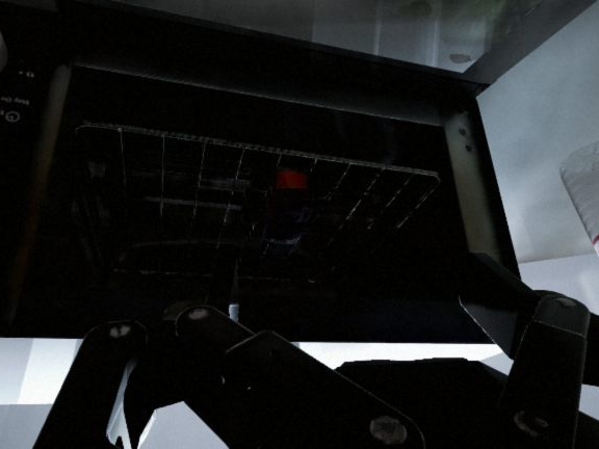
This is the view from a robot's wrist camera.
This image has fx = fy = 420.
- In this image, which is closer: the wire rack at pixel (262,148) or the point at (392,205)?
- the wire rack at pixel (262,148)
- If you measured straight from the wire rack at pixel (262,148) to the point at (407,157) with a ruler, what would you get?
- 14.7 cm
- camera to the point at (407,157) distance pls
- 35.5 cm
